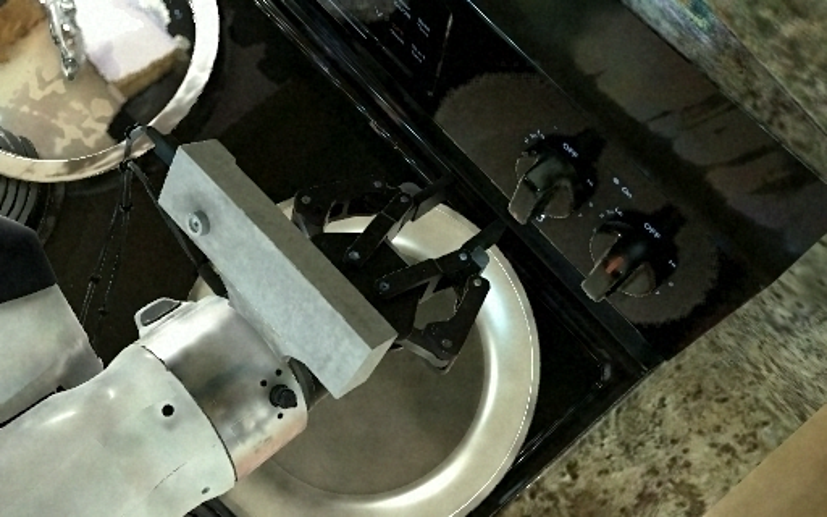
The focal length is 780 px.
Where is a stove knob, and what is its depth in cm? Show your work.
Pixel: (548, 181)
Opposite edges: (518, 184), (581, 184)
Size in the image = 581 - 518 = 63 px
Physical size ~ 4.0 cm
Distance from the camera = focal length * physical size / size in the image = 780 * 4.0 / 63 = 49.5 cm
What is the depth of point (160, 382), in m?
0.356
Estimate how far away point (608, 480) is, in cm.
73.7
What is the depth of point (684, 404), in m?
0.753
